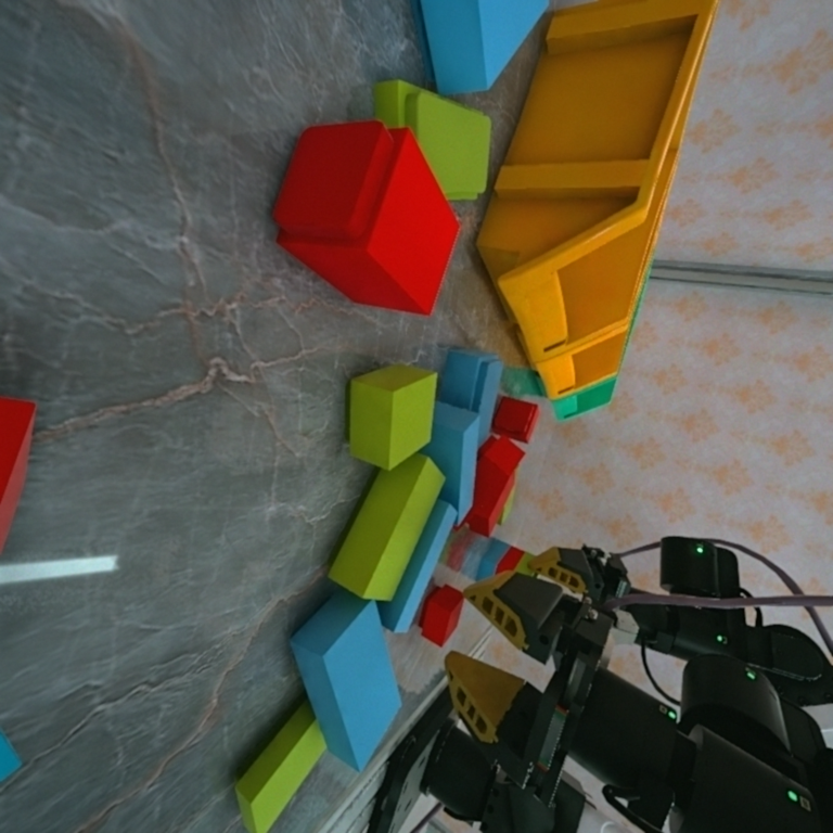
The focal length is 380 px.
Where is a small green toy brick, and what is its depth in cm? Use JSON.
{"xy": [392, 431], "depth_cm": 13.7}
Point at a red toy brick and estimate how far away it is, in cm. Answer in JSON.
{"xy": [355, 206], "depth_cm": 8.6}
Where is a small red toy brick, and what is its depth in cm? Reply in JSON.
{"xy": [439, 603], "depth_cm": 29.7}
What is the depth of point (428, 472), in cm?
17.7
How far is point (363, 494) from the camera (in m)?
0.176
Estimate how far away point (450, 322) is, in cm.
20.9
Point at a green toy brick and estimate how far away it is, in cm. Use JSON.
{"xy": [291, 745], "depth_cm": 15.8}
